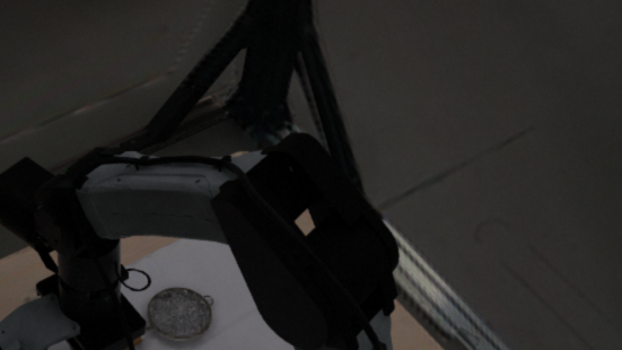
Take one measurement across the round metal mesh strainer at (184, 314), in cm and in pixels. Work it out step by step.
Actual size ≈ 7.1 cm
Edges: (146, 310), (211, 318)
Size in pixels = √((211 - 146)² + (318 - 310)²) = 65 px
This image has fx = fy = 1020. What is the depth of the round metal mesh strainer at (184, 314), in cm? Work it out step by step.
Depth = focal length × actual size / size in pixels = 1020 × 7.1 / 65 = 111.4 cm
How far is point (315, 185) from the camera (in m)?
0.728
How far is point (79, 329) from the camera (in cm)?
95.6
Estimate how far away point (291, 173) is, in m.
0.730
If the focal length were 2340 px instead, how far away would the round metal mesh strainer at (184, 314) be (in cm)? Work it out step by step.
Depth = focal length × actual size / size in pixels = 2340 × 7.1 / 65 = 255.6 cm
